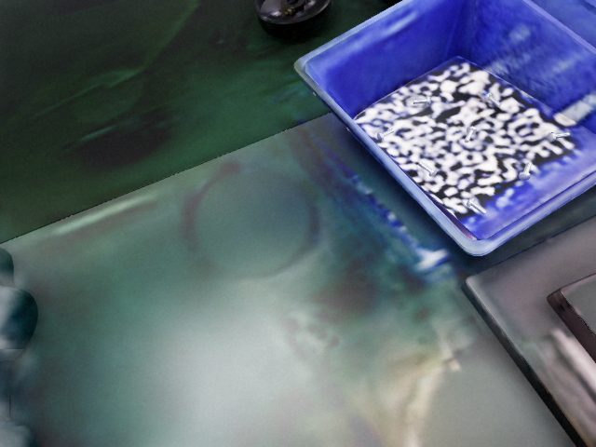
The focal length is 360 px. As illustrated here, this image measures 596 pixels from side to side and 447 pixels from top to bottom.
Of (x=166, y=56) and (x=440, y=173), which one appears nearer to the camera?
(x=440, y=173)

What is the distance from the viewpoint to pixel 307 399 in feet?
0.56

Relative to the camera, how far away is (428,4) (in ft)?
0.66

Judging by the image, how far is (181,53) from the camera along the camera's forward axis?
0.31 m

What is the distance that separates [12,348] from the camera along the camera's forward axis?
0.20 meters

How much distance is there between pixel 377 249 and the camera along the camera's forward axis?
0.20 meters

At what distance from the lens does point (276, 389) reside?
0.17 m

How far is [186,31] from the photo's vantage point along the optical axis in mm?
320

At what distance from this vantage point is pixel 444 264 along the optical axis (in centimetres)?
18.9

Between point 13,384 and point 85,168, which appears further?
point 85,168

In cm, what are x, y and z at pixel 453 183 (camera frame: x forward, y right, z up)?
(19.6, 8.6, 2.2)

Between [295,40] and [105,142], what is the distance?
0.17 meters

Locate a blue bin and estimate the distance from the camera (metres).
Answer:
(382, 49), 0.207 metres

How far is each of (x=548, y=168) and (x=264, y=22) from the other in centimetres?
22.5

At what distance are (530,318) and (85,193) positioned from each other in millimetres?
279

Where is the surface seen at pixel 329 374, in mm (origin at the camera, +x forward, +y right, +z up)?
(174, 15, -74)

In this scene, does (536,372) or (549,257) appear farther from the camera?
(549,257)

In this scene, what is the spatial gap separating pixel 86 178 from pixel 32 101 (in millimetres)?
119
